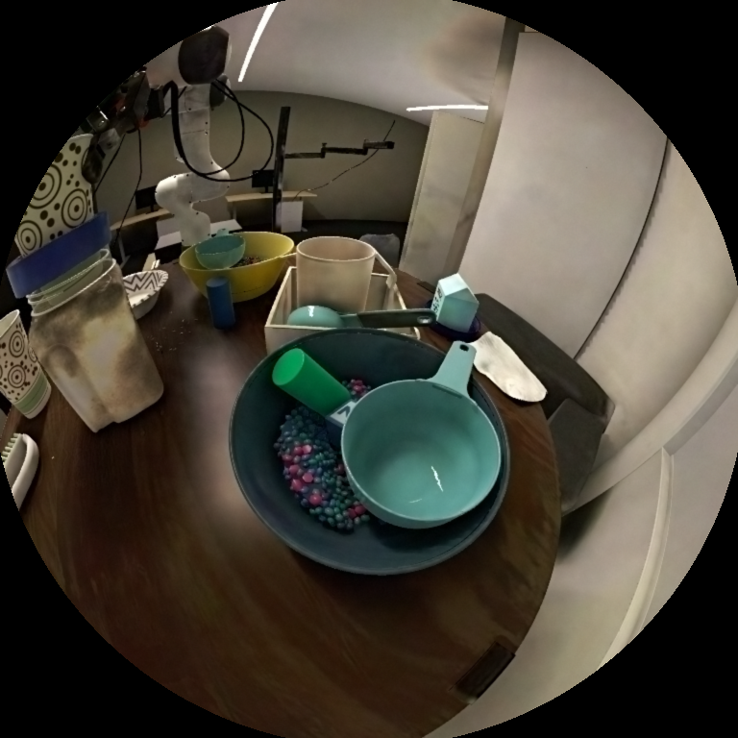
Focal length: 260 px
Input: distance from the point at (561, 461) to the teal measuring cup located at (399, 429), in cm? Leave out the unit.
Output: 76.9
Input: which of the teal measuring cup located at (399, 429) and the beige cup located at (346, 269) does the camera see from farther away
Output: beige cup
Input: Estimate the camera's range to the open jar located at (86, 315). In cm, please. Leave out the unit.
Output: 10.3
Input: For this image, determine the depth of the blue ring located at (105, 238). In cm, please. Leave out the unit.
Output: 10.0
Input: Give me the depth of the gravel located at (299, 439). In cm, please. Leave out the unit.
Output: 17.3
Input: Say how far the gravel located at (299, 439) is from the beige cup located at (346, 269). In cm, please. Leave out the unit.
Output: 14.8
